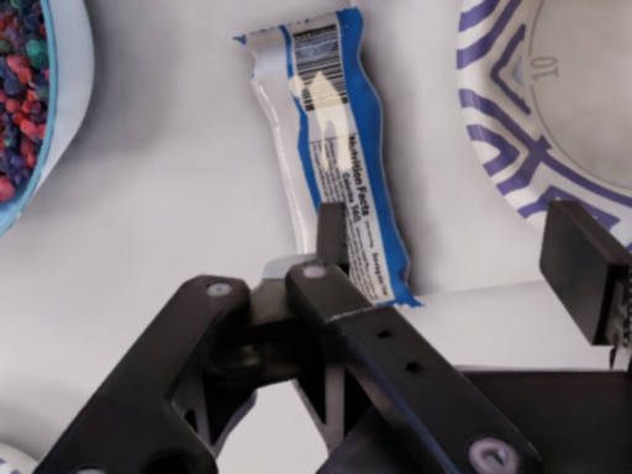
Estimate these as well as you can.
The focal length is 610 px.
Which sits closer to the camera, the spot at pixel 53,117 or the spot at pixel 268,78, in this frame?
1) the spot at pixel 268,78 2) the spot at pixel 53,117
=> 2
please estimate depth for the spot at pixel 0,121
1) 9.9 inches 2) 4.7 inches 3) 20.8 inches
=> 1
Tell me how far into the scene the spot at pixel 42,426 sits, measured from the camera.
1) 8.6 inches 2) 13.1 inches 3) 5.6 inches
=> 2
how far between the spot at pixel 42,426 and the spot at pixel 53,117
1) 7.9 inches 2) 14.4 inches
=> 1
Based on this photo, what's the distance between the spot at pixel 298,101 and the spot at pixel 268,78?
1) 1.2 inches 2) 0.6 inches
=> 2
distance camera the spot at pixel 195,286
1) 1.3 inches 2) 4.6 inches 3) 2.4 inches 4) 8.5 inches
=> 2
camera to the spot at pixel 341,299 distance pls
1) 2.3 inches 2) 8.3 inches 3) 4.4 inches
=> 3
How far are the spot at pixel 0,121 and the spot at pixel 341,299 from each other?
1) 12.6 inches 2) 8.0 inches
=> 2
